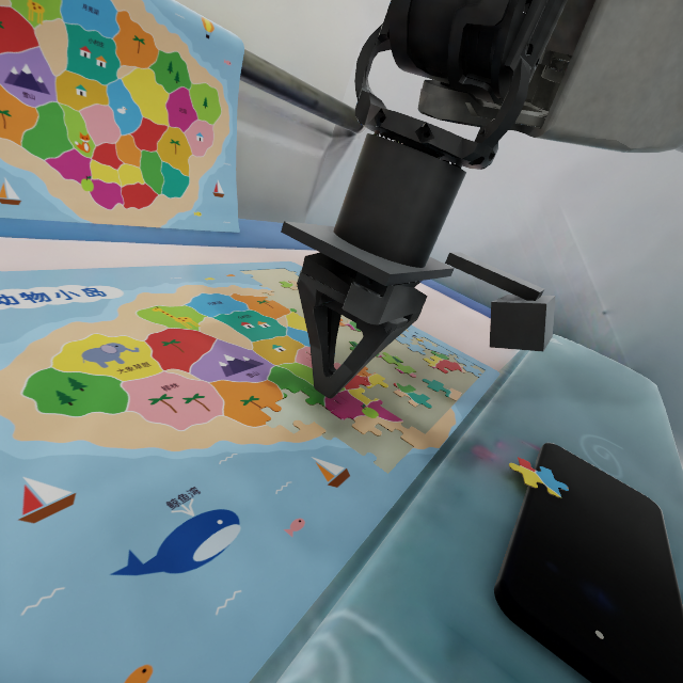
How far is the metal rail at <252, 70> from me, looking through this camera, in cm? 60.8
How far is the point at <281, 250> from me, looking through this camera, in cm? 62.6
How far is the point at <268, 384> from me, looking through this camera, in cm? 28.7
